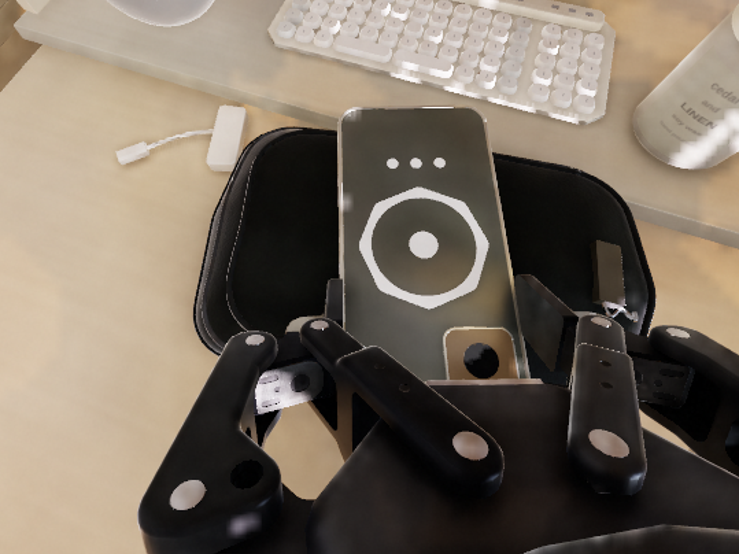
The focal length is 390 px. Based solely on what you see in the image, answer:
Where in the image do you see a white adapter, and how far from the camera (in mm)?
(218, 159), 278 mm

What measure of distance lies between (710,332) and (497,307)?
0.202 m

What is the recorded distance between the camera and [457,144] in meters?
0.184

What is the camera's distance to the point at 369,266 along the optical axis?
0.166 metres

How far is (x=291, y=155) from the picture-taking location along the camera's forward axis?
0.221 m

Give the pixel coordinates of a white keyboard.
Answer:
(535,59)

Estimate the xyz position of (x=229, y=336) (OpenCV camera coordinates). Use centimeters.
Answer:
(-7.5, 3.0, 20.3)

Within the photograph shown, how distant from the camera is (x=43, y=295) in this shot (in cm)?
25.3

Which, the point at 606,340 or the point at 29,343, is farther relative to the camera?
the point at 29,343

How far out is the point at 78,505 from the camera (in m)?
0.222

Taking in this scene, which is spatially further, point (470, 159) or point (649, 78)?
point (649, 78)

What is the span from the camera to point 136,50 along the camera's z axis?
301 mm

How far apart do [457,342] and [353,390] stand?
76 mm

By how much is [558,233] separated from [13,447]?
0.337m

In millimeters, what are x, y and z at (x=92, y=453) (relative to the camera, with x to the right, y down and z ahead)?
(-167, 104, 230)

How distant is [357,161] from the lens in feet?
0.586

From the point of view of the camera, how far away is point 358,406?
0.325 feet

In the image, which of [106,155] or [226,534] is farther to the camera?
[106,155]

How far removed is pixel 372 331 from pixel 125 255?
20.9 cm
